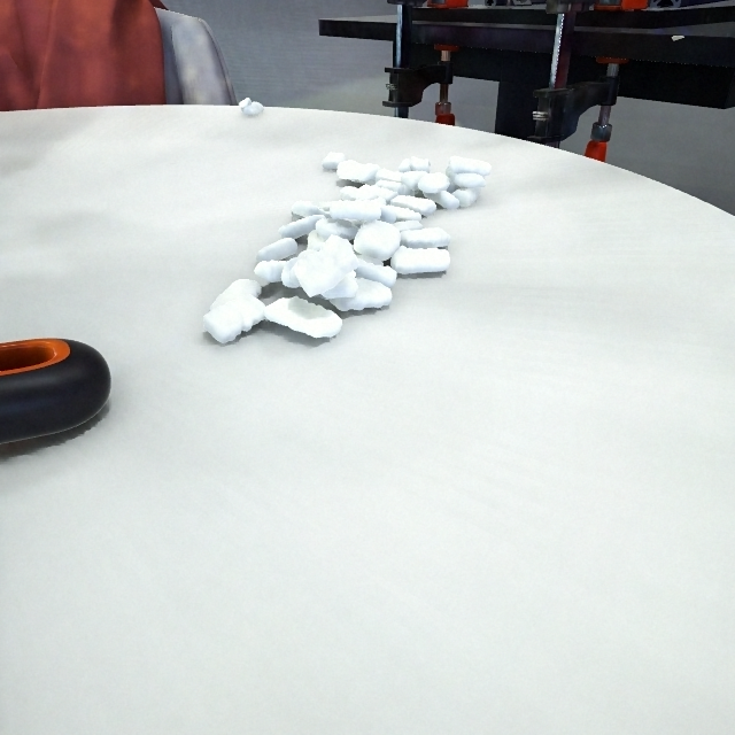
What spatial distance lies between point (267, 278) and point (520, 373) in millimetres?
119

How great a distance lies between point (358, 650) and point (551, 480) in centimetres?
7.5

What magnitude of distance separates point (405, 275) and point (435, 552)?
16.7 centimetres

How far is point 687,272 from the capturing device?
0.288 m

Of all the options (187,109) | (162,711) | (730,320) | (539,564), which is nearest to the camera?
(162,711)

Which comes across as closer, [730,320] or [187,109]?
[730,320]

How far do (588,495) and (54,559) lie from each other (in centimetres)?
14.1

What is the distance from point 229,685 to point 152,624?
2.4 cm

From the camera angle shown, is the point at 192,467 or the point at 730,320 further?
the point at 730,320

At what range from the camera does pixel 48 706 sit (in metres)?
0.119

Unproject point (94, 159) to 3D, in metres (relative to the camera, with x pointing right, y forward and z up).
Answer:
(-0.220, 0.482, 0.168)

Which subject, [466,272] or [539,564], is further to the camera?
[466,272]

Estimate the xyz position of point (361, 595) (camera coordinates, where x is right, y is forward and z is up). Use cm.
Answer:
(-0.1, 14.0, -5.3)

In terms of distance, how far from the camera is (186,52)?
0.891m

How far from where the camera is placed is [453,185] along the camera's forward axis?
37.9cm

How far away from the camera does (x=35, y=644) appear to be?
13.0cm

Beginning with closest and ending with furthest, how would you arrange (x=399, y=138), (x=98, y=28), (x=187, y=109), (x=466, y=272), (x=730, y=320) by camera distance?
1. (x=730, y=320)
2. (x=466, y=272)
3. (x=399, y=138)
4. (x=187, y=109)
5. (x=98, y=28)

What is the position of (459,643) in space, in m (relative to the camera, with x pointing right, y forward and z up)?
(0.020, 0.129, -0.060)

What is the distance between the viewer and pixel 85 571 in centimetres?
14.6

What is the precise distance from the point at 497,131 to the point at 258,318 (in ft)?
1.842

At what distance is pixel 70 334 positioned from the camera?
9.59 inches

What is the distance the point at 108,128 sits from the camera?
58.2 cm

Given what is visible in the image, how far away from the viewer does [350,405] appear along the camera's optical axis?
20.1 centimetres
